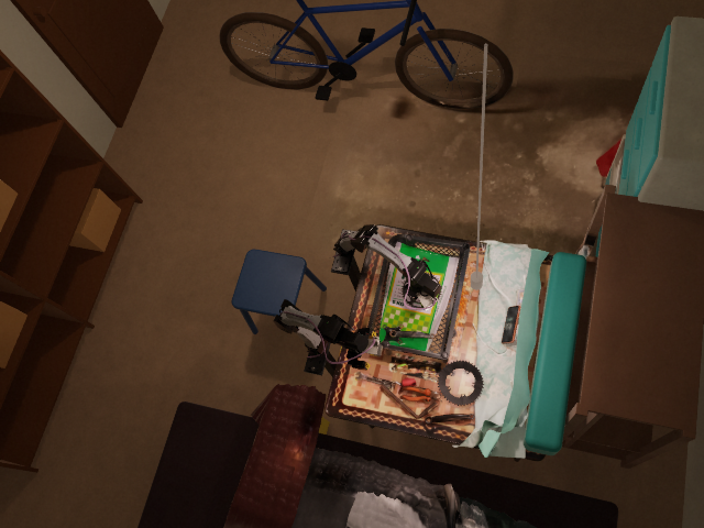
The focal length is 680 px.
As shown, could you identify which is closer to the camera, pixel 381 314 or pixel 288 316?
pixel 288 316

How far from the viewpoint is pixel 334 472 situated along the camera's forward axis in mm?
2828

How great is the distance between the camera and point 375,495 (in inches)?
107.31

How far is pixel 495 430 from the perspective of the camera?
8.627ft

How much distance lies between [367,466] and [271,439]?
17.03 inches

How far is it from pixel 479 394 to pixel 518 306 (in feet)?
1.283

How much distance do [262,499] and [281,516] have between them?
4.11 inches

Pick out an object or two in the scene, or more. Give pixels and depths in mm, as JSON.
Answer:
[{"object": "black plastic crate", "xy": [462, 262], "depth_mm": 2823}, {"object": "reddish-brown blanket", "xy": [286, 469], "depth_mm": 2861}, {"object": "black chainring", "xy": [471, 366], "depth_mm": 2743}, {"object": "pale green tablecloth", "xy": [499, 360], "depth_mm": 2731}]

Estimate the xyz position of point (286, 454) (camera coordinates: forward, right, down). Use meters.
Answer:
(2.879, -0.278, 0.811)

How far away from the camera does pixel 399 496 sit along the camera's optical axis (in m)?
2.735

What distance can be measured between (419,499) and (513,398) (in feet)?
1.918

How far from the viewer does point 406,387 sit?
8.982 ft

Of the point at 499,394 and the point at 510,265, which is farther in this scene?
the point at 510,265

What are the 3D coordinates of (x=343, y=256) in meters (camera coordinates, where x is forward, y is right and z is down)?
(3.012, -0.037, -0.032)

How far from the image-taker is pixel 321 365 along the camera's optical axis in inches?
111.76

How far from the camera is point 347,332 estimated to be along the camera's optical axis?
2.347 m

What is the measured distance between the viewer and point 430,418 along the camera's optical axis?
8.837ft

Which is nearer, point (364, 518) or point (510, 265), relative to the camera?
point (364, 518)
